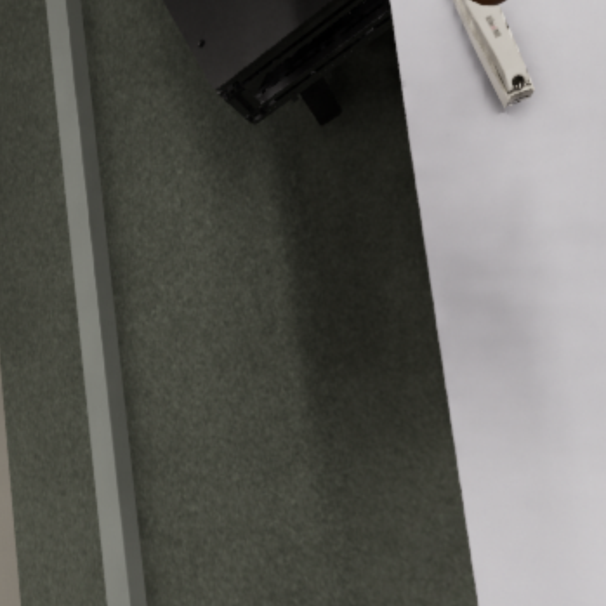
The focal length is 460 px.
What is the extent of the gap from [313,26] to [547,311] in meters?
0.428

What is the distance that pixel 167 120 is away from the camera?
959 millimetres

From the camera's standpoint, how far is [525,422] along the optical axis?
0.221m

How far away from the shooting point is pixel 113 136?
39.17 inches

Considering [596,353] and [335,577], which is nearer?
[596,353]

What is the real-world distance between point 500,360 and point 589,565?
0.290ft

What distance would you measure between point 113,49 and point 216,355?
75.0cm

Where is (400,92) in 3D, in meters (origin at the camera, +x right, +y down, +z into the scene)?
(0.177, -0.391, 0.843)

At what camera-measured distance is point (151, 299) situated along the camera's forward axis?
99.1 centimetres

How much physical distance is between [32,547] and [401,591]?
85.8 centimetres

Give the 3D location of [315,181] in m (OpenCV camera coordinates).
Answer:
(0.021, -0.240, 0.890)

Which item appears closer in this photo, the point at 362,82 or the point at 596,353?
the point at 596,353

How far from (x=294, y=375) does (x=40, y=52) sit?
1.009 m

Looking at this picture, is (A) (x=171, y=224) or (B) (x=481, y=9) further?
(A) (x=171, y=224)

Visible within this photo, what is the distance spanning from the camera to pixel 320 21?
49.0cm

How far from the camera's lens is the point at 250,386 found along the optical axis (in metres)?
0.945

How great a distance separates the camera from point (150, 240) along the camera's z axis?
98.5 centimetres

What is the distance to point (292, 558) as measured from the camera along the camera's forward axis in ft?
3.094

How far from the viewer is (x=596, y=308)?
0.696ft

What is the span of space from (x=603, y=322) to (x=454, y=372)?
0.063 m

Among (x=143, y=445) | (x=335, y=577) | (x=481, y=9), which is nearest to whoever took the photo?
(x=481, y=9)

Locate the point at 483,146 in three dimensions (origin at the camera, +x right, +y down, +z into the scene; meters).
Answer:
(0.082, -0.073, 0.217)

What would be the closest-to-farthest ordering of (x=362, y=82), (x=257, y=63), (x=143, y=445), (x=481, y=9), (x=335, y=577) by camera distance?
(x=481, y=9), (x=257, y=63), (x=362, y=82), (x=335, y=577), (x=143, y=445)
